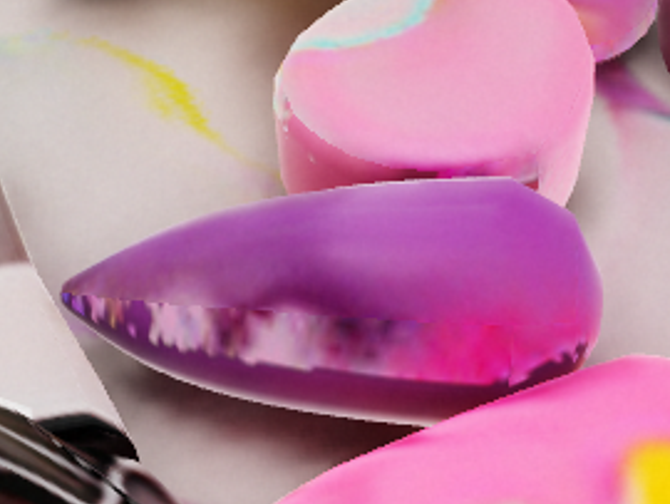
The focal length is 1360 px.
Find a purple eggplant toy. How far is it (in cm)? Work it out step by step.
Position in the image: (440, 328)
Edge pixels: (89, 328), (602, 289)
Apparent size = sqrt((602 - 89)^2 + (328 - 289)^2) = 514 px
True size ≈ 5.7 cm
Distance = focal length * true size / apparent size = 1360 * 5.7 / 514 = 15.1 cm
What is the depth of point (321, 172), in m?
0.162
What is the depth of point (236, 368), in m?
0.148
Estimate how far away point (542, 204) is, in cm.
14.1
